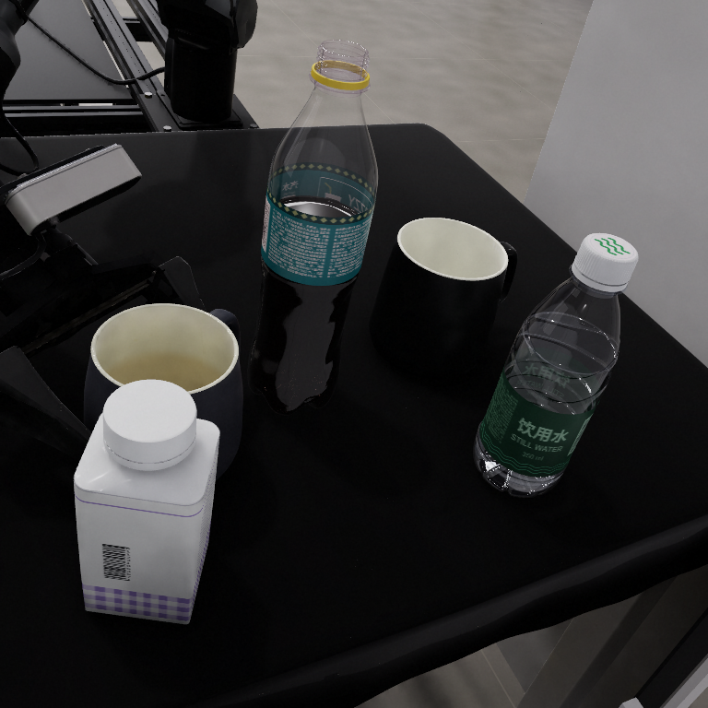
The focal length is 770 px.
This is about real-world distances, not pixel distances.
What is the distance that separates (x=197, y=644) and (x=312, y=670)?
0.062m

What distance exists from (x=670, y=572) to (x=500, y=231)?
1.165 ft

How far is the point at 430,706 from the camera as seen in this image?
116.9 centimetres

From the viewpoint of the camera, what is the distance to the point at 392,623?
41.9 cm

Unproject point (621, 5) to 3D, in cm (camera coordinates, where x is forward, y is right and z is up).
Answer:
(69.4, 24.1, 31.3)

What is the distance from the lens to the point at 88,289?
0.471 metres

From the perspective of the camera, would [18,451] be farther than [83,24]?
No

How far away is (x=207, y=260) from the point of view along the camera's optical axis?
0.653 meters

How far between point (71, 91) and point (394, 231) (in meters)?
0.528

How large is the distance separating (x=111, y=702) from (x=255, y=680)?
2.71 inches

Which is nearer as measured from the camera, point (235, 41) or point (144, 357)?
point (144, 357)

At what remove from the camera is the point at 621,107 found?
28.00 inches

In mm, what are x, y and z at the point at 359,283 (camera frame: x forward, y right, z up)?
(665, 5, 61)

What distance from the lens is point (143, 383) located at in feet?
1.148

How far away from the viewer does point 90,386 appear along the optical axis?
0.417m

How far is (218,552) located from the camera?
435mm
